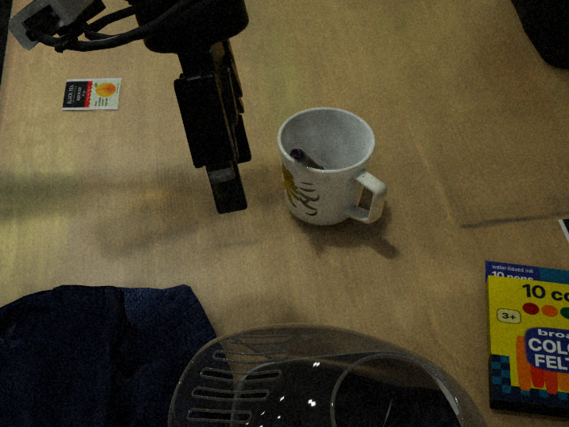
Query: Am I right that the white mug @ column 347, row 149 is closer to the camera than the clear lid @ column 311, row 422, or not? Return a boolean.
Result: false
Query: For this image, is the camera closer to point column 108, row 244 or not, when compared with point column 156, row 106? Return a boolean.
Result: true
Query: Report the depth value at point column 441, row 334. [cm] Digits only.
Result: 83.9
